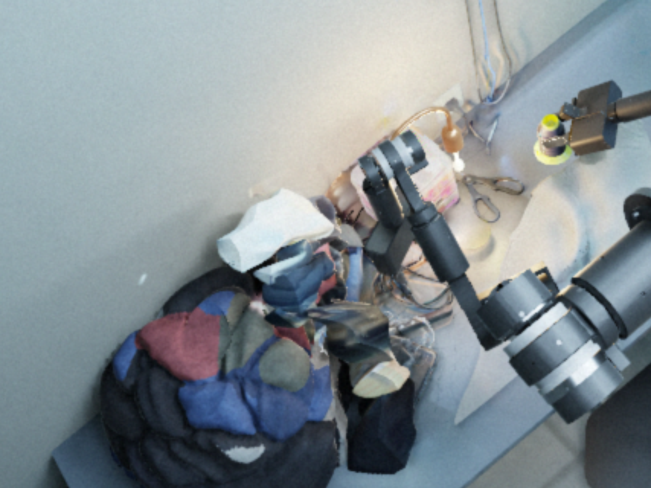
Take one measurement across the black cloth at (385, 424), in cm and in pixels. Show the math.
Physical size ≈ 10.7 cm
Opposite edges: (359, 422), (415, 428)
Size in pixels = √((415 - 359)² + (428 - 422)²) = 56 px
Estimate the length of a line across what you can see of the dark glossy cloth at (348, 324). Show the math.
Physical size ≈ 11.4 cm
Opposite edges: (347, 300), (352, 362)
Size in pixels = √((352 - 347)² + (362 - 300)²) = 62 px
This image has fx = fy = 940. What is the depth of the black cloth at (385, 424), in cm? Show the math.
Depth = focal length · physical size / size in pixels = 940 · 10.7 / 56 = 179.6 cm
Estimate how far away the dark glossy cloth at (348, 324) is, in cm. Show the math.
Depth = focal length · physical size / size in pixels = 940 · 11.4 / 62 = 172.8 cm
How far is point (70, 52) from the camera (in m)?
1.391
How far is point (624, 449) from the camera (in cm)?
233.8
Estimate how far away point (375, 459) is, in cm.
172.5
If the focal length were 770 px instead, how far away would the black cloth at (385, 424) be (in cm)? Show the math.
Depth = focal length · physical size / size in pixels = 770 · 10.7 / 56 = 147.1 cm
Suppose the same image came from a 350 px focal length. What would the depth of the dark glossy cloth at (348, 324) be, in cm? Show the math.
Depth = focal length · physical size / size in pixels = 350 · 11.4 / 62 = 64.4 cm
